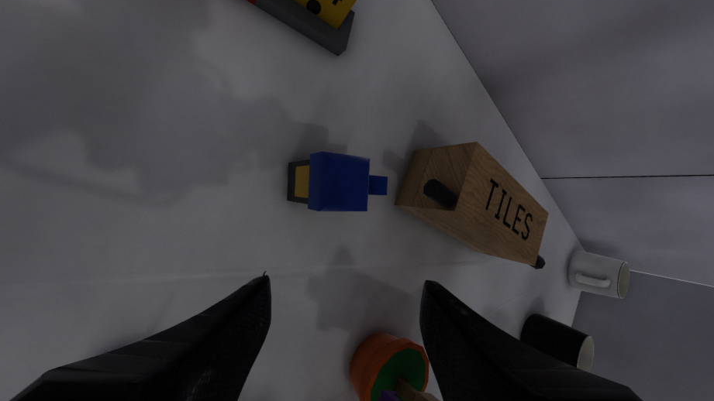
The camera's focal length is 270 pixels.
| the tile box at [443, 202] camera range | 25.2 centimeters |
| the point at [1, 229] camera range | 15.5 centimeters |
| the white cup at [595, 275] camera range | 59.7 centimeters |
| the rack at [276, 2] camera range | 21.9 centimeters |
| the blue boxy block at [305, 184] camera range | 21.4 centimeters |
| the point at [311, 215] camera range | 26.6 centimeters |
